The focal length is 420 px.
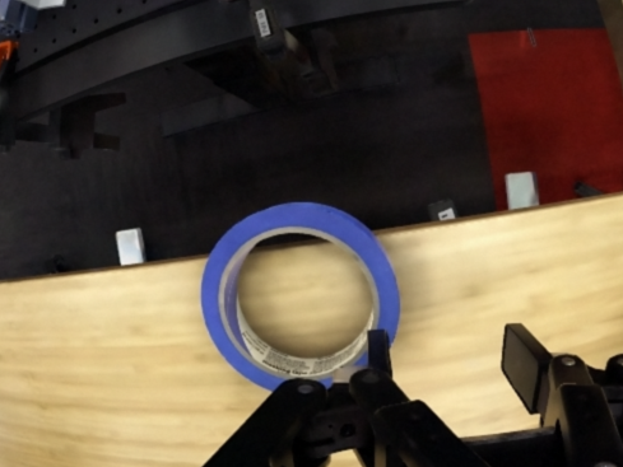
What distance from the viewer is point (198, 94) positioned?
1.054 metres

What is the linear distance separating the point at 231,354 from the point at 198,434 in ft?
0.291

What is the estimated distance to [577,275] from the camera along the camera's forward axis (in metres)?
0.208

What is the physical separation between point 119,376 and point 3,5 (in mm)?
328

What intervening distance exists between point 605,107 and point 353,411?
1189 mm

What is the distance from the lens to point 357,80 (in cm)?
90.9

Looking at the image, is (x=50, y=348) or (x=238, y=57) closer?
(x=50, y=348)

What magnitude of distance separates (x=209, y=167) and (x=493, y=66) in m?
0.789

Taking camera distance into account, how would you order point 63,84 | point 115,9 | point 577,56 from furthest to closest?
point 577,56, point 63,84, point 115,9

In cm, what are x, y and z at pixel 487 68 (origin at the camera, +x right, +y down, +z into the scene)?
(44.2, -42.5, 94.1)

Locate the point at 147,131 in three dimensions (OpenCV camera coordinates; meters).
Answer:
(-0.466, -0.276, 1.089)

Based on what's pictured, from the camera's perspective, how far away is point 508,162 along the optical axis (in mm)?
971

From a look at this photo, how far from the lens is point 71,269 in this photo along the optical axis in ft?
3.910

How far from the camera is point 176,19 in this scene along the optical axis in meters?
0.306

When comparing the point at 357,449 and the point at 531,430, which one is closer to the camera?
the point at 531,430

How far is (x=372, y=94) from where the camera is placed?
3.263ft

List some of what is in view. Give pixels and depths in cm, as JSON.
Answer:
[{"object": "blue masking tape", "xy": [255, 359], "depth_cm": 21.3}]

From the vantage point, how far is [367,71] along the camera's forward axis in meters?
0.902
